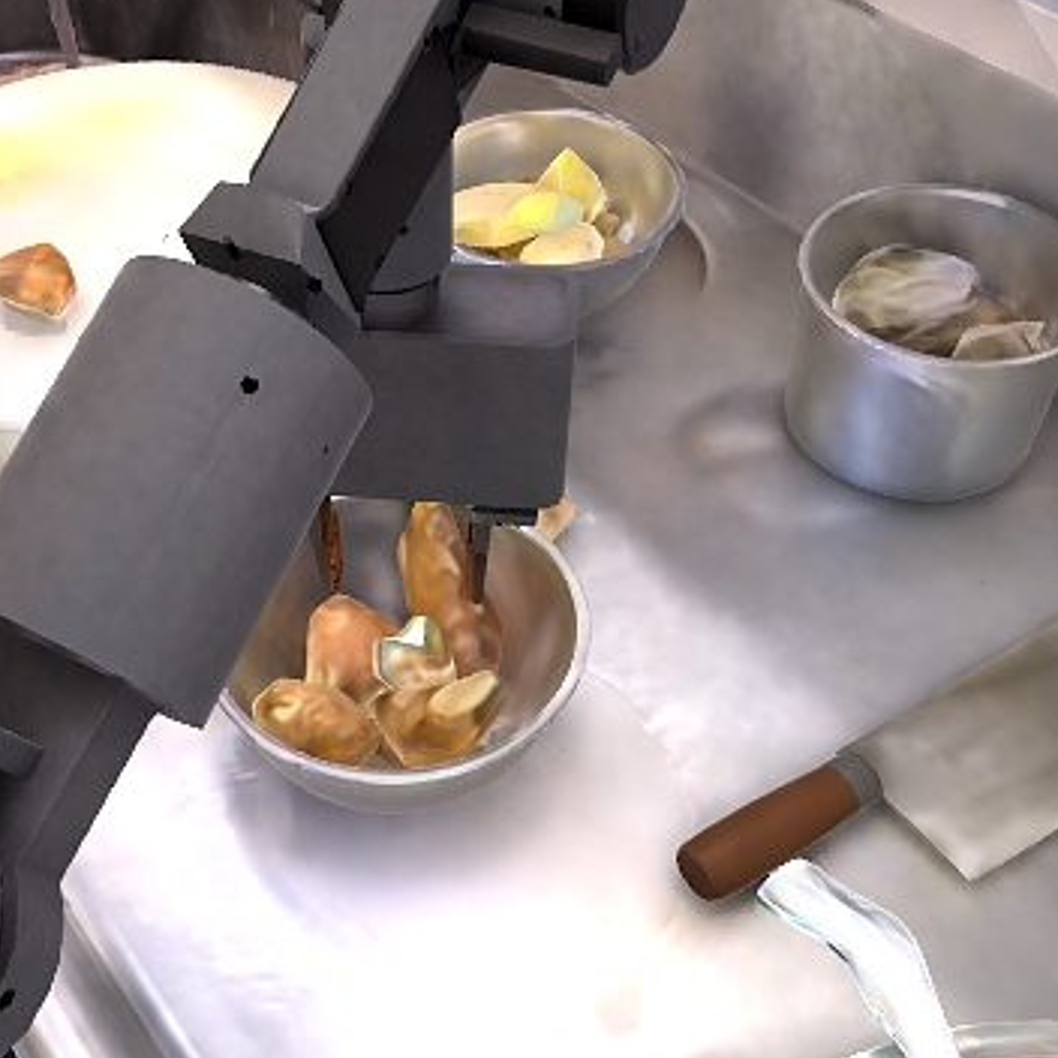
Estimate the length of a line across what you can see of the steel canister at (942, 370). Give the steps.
Physical size ≈ 18.3 cm
Endpoints: (928, 501), (962, 186)
Size in pixels = √((962 - 928)² + (501 - 186)²) = 317 px
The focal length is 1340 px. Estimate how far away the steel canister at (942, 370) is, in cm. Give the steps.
Depth = focal length · physical size / size in pixels = 1340 · 18.3 / 317 = 77.4 cm
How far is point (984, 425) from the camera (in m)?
0.702
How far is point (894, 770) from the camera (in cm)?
62.4
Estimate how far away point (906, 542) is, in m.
0.732
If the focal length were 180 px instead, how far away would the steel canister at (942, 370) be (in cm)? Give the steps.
Depth = focal length · physical size / size in pixels = 180 · 18.3 / 317 = 10.4 cm
